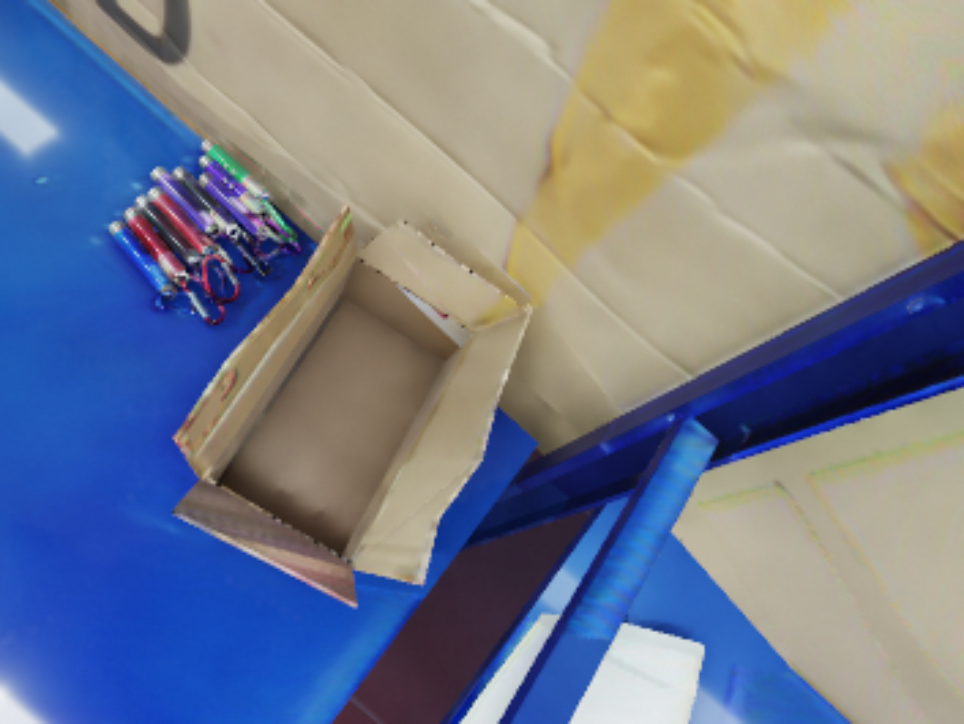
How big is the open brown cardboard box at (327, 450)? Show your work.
Real size ~ 22.9 cm
Opposite edges: (270, 563), (434, 244)
Apparent size = sqrt((434 - 270)**2 + (563 - 244)**2) = 359 px
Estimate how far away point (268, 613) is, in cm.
46.7
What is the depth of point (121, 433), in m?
0.478
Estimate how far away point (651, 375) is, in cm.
47.0
